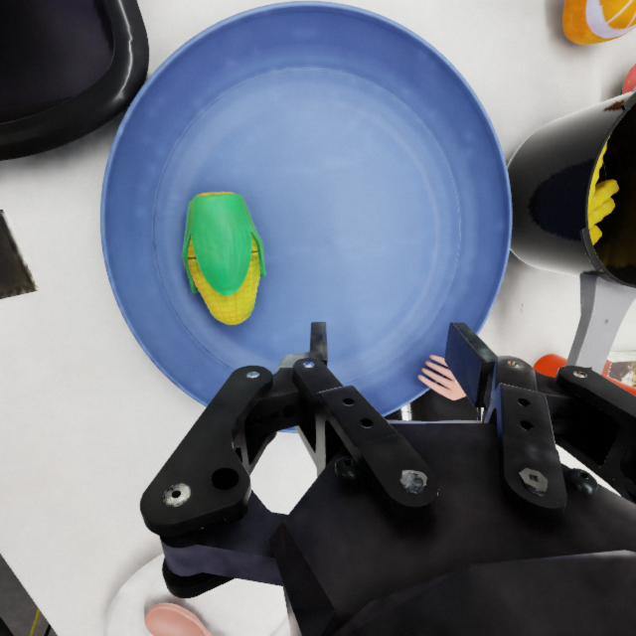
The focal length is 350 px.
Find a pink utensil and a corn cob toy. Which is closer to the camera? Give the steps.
Pink utensil: pixel (455, 388), depth ≈ 25.1 cm
Corn cob toy: pixel (224, 239), depth ≈ 19.0 cm
Depths: 19.0 < 25.1
Answer: corn cob toy
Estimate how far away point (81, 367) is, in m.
0.238
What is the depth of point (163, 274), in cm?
22.3
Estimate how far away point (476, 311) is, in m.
0.253
